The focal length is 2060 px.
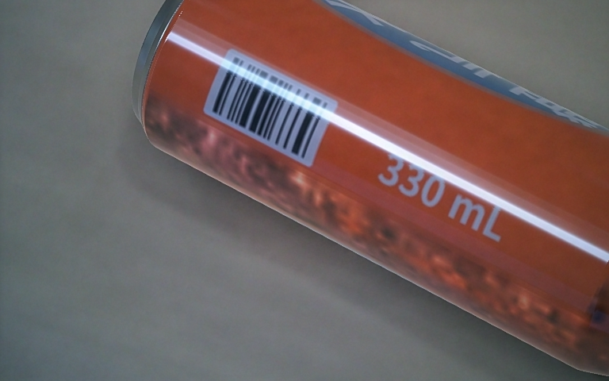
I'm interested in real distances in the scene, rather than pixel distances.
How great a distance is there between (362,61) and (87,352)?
0.111 meters

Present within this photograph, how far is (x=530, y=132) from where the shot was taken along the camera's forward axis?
496 mm

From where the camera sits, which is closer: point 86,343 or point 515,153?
point 515,153

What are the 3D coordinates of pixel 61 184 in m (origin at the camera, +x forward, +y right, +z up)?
(0.568, -0.067, 0.002)

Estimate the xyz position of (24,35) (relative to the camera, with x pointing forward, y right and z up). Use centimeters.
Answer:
(58.8, -8.0, 4.4)

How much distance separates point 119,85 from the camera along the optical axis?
578 millimetres

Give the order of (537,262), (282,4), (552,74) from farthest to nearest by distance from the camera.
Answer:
1. (552,74)
2. (282,4)
3. (537,262)

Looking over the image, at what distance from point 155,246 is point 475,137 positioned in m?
0.106

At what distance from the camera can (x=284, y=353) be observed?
541 millimetres

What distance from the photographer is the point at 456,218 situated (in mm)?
493

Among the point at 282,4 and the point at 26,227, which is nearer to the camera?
the point at 282,4

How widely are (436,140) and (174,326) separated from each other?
9.7 cm

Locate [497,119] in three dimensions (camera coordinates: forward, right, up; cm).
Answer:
(49.8, 4.7, 1.7)

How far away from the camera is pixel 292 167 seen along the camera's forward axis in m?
0.510

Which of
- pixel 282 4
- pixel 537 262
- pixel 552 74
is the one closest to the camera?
pixel 537 262

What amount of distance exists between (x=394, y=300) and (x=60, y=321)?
9.0 centimetres

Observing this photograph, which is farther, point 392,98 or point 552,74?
point 552,74

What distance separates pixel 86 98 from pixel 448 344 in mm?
126

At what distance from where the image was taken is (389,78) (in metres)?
0.505

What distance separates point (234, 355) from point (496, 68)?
0.351 feet

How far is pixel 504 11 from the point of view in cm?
57.1

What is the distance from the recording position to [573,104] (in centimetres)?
55.7

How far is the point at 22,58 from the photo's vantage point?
58.5cm
